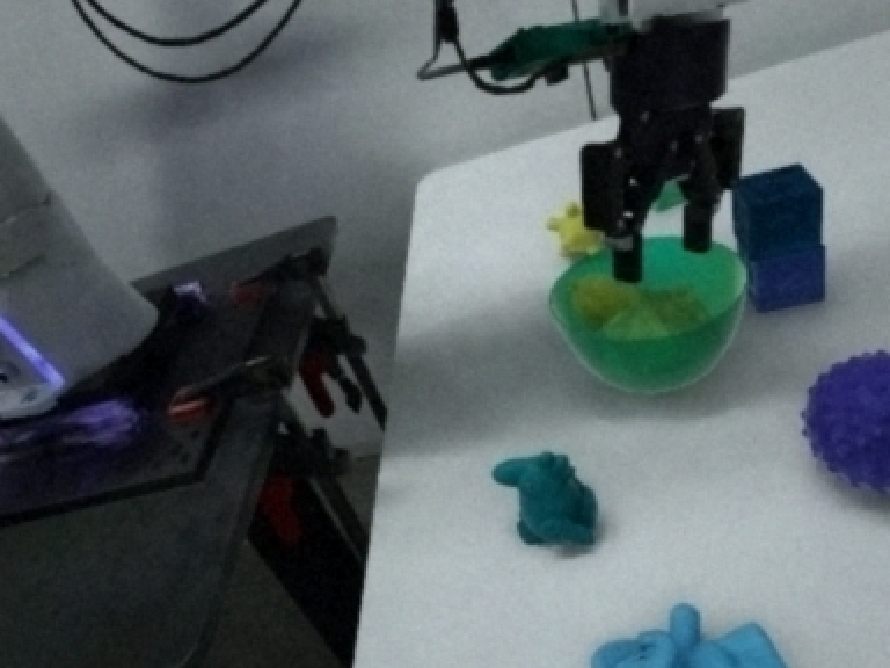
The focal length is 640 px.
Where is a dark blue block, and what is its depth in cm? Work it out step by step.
Position in the image: (761, 219)
Edge pixels: (732, 221), (822, 203)
Size in pixels = sqrt((822 - 732)**2 + (221 - 203)**2) = 92 px
True size ~ 7.5 cm
Depth = focal length * true size / size in pixels = 640 * 7.5 / 92 = 52.2 cm
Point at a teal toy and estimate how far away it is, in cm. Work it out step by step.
Position in the image: (545, 518)
Edge pixels: (530, 457), (570, 542)
Size in pixels = sqrt((570 - 530)**2 + (542 - 457)**2) = 94 px
True size ~ 6.4 cm
Depth = focal length * true size / size in pixels = 640 * 6.4 / 94 = 43.6 cm
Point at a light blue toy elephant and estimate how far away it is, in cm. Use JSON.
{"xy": [742, 666], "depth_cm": 32.6}
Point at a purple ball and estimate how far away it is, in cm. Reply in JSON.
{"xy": [851, 416], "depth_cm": 36.9}
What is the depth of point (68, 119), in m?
1.148
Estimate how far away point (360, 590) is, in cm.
78.4
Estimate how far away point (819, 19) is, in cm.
96.3
